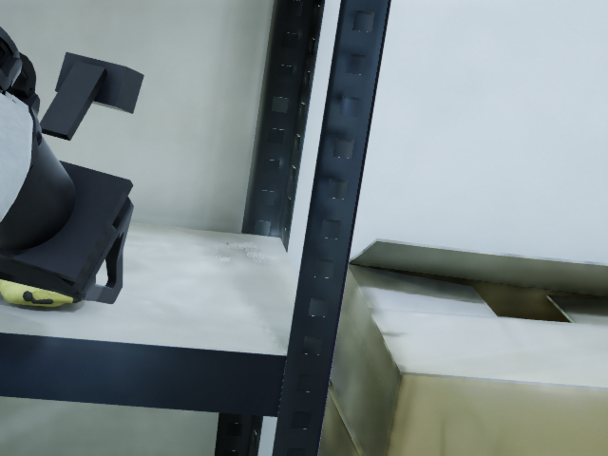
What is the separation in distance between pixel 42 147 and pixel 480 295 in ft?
2.297

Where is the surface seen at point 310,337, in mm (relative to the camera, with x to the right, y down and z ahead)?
(5, 81, 984)

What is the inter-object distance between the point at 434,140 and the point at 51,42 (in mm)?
368

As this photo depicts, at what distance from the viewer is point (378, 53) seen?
92.8cm

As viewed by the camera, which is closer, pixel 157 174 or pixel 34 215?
pixel 34 215

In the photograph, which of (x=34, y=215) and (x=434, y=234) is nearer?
(x=34, y=215)

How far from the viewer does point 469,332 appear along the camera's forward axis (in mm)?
1161

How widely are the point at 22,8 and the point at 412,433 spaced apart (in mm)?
503

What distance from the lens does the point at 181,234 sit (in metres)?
1.238

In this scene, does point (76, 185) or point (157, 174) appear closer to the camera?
point (76, 185)

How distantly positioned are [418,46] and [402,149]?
0.326 feet

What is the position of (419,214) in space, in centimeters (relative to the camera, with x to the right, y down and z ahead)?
(11.2, -1.3, 129.4)

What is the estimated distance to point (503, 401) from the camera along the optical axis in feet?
3.548

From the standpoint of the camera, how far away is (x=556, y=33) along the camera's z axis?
1.261 meters

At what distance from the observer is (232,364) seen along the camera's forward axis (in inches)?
38.71

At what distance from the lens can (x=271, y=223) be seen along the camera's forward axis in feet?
4.173

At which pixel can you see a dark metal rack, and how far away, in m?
(237, 322), 1.039 m

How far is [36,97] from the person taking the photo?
702 millimetres
